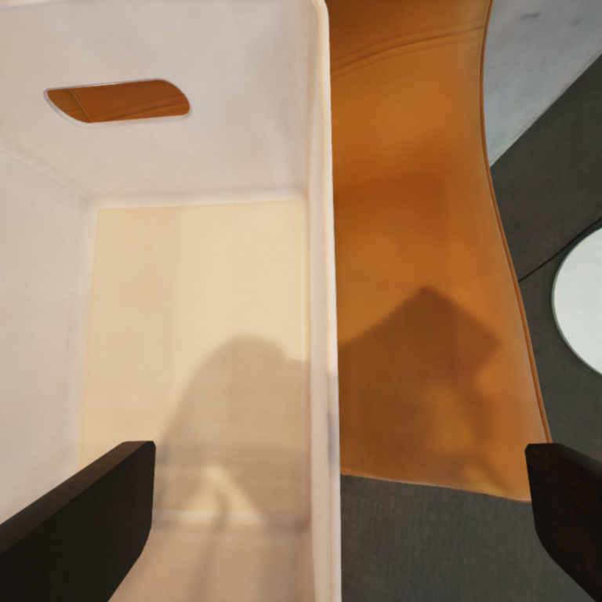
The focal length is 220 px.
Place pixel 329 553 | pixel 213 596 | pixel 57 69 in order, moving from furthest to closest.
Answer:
pixel 213 596 > pixel 57 69 > pixel 329 553

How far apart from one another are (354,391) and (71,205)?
1.225ft

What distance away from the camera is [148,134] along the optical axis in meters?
0.182

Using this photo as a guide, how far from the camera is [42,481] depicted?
22.1 cm

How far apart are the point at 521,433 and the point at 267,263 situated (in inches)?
10.82

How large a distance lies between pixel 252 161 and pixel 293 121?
5.7cm

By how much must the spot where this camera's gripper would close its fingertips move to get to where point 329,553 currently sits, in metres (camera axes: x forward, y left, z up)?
(0.020, -0.002, -0.049)

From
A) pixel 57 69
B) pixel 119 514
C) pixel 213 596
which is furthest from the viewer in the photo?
pixel 213 596

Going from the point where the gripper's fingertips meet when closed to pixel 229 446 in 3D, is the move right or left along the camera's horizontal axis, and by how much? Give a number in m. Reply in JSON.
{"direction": "left", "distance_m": 0.085}

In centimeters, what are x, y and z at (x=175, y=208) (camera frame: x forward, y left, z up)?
(26.4, 15.0, 11.0)

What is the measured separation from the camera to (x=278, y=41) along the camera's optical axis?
0.125 m

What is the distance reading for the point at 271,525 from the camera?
0.729 ft

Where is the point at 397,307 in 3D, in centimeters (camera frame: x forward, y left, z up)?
(22.4, -9.7, -0.7)

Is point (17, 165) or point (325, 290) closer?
point (325, 290)

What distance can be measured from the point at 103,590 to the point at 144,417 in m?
0.266

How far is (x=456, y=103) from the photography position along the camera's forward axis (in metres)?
0.211

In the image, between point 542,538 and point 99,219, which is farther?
point 99,219

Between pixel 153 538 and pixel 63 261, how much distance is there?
0.297 metres

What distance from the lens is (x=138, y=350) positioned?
9.99 inches

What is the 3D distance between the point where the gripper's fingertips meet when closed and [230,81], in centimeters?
21.2

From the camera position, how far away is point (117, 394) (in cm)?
25.1

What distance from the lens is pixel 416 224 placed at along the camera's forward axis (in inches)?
8.80

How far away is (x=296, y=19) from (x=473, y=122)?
19.7 cm

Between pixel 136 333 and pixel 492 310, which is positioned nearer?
pixel 492 310

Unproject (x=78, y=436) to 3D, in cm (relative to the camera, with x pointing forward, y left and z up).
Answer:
(24.7, 24.8, -15.1)

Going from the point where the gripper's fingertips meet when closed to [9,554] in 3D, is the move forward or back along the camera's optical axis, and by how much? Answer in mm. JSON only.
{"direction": "back", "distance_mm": 36}

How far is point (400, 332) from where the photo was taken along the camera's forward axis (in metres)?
0.219
